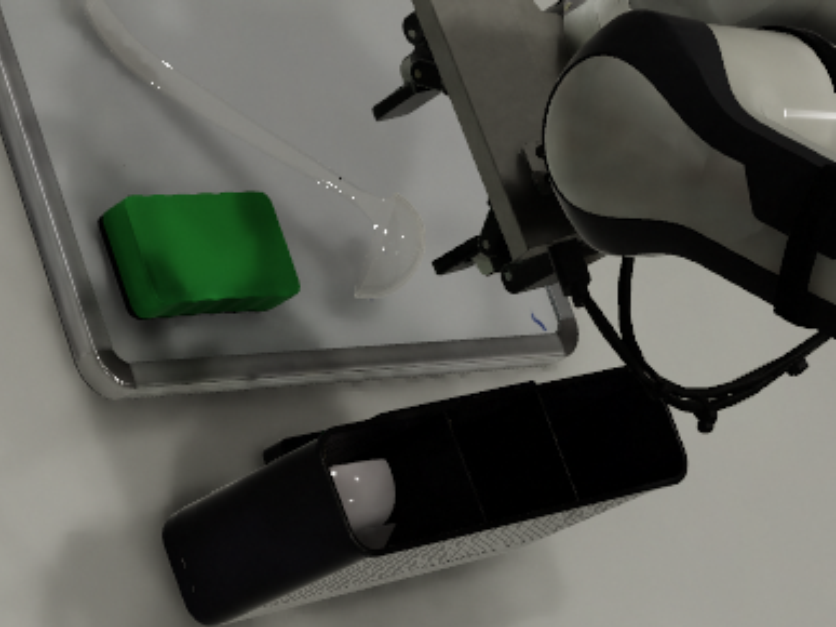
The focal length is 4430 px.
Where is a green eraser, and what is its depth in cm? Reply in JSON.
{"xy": [158, 258], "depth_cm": 207.8}
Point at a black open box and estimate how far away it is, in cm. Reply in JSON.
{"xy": [491, 489], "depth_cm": 213.6}
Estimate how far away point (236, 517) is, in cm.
202.4
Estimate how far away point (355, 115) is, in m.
2.27
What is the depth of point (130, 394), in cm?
207.4
